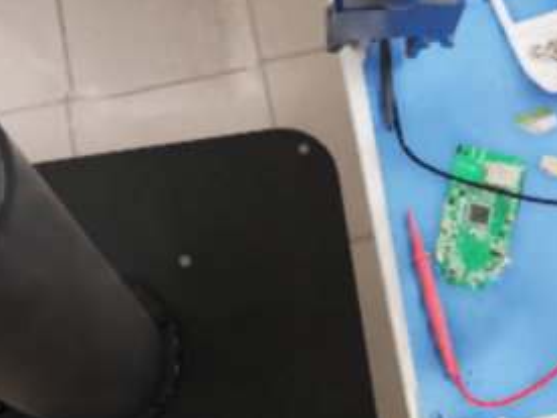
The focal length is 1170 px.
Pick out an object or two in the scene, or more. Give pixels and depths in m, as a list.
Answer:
- green circuit board (475,235): 0.867 m
- blue mat (523,344): 0.844 m
- red multimeter probe (434,309): 0.845 m

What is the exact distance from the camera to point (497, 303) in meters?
0.854

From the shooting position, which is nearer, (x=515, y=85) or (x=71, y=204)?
(x=515, y=85)

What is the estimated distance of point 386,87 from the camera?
2.951 feet

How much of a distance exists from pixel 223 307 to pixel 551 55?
553 millimetres

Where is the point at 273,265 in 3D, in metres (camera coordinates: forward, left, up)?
(1.332, 0.005, -0.064)

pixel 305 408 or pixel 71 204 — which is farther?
pixel 71 204

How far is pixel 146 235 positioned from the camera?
4.436 feet

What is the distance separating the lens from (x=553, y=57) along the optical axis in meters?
0.899

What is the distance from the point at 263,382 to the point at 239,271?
12.8 cm

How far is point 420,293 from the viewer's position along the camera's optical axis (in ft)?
2.821

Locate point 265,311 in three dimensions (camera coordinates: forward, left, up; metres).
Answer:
(1.316, 0.014, -0.115)

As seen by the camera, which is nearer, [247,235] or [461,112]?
[461,112]

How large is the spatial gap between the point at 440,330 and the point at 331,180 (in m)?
0.534

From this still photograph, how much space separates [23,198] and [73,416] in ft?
1.495

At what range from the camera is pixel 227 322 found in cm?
131.6

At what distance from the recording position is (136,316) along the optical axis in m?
1.154

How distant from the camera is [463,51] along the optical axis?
916mm
